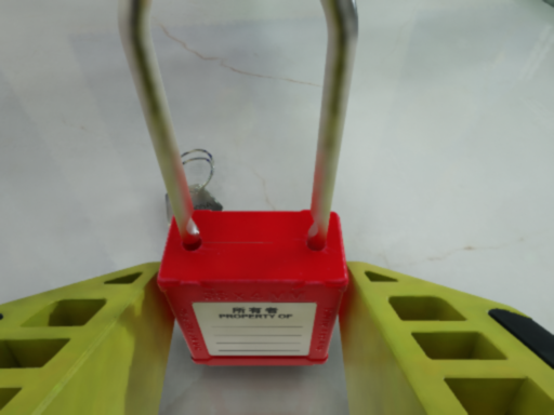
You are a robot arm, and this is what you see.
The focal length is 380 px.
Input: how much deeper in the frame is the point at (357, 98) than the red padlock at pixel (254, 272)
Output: 14.2 centimetres
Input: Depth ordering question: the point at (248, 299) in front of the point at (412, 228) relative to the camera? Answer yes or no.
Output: yes
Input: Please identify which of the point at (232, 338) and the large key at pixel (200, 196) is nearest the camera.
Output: the point at (232, 338)
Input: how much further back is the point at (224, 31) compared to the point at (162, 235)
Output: 12.2 centimetres
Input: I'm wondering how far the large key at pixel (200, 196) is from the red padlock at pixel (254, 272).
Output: 9.1 centimetres
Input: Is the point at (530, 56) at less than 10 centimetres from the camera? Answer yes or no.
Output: no
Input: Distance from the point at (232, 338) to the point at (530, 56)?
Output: 27.7 centimetres
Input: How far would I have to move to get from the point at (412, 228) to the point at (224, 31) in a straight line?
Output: 20.3 centimetres
